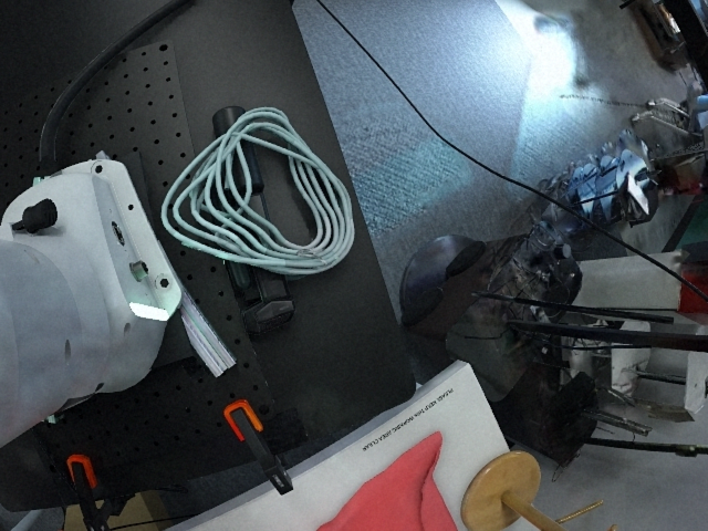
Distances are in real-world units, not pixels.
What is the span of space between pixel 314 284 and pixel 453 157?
3.767ft

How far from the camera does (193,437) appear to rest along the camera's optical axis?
1.060 feet

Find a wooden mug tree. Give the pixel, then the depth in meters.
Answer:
[485,496], 0.476 meters

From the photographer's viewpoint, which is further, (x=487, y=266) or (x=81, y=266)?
(x=487, y=266)

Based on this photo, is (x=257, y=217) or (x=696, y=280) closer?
(x=257, y=217)

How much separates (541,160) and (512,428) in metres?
1.162

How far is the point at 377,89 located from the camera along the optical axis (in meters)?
1.289

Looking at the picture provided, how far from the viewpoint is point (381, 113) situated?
1285 mm

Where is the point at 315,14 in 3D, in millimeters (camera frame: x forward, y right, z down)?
(1247, -157, -1033)

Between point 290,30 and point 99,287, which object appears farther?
point 290,30

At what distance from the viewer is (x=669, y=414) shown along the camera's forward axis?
2.431 ft

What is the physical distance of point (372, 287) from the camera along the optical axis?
1.314 ft

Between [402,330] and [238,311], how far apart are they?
0.963 meters

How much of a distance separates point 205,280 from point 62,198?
0.163 metres

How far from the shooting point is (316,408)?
14.71 inches

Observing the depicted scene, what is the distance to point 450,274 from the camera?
3.970ft

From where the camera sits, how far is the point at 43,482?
0.270m

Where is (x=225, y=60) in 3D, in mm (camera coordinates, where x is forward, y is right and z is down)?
(372, -156, -248)
